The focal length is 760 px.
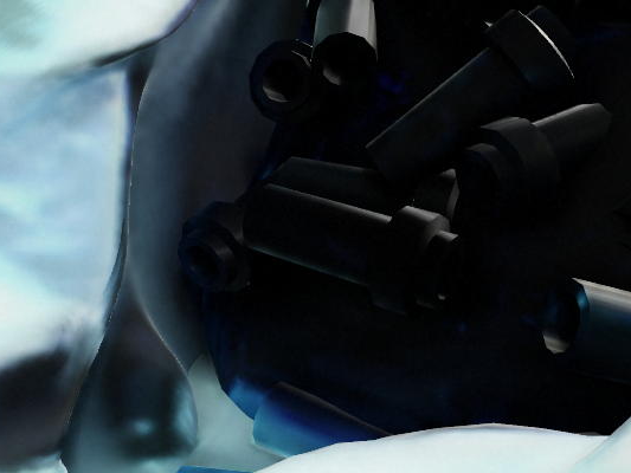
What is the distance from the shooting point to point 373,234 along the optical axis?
17.4 centimetres

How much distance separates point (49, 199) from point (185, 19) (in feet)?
0.182

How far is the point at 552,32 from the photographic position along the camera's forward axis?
17.6cm

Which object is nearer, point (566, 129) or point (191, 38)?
point (566, 129)

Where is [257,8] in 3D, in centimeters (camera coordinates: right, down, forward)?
(-2.0, -7.7, 25.7)

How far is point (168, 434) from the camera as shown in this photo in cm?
18.9

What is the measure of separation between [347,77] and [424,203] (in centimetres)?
4.7

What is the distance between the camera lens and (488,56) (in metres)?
0.182

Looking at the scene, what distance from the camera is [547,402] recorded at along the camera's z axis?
0.166 metres

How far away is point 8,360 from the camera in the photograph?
0.468 feet

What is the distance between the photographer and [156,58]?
0.621ft

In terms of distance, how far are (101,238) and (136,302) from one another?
0.070 ft

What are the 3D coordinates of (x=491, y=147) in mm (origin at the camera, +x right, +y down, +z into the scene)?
(40, -20, 173)

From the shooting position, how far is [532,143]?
6.68 inches

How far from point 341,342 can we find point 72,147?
82 mm

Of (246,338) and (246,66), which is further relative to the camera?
(246,66)

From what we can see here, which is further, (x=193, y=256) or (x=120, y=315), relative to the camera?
(x=193, y=256)
